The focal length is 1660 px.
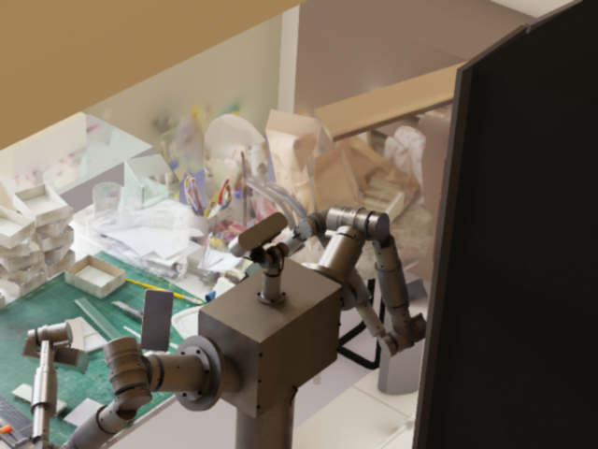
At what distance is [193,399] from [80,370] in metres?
0.609

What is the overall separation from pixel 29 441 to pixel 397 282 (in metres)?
0.988

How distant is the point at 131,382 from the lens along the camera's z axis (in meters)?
3.457

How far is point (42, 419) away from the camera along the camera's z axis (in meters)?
3.760

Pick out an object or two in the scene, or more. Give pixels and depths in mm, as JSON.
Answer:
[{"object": "open box", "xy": [101, 283], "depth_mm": 4645}, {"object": "dark flat rectangular slab", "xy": [151, 340], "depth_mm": 4282}]

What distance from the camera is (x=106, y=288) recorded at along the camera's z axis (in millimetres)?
4591

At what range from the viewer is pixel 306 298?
12.234 ft

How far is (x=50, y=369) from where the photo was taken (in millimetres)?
3871

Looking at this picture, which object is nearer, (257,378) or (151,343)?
(257,378)

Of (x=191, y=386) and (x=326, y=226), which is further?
(x=326, y=226)

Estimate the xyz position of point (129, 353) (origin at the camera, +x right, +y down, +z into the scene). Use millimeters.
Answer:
(-357, 270, 3485)

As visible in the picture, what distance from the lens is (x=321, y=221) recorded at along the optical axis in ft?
13.829

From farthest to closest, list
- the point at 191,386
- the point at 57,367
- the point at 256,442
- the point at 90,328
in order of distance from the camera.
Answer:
the point at 90,328 > the point at 57,367 > the point at 256,442 > the point at 191,386

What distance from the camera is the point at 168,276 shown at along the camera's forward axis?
467.8 centimetres

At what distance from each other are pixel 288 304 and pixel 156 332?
0.673 m

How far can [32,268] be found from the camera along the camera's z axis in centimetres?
457.1

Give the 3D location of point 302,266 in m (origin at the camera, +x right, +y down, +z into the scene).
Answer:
(0.008, 0.096, 3.836)

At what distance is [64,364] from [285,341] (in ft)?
2.295
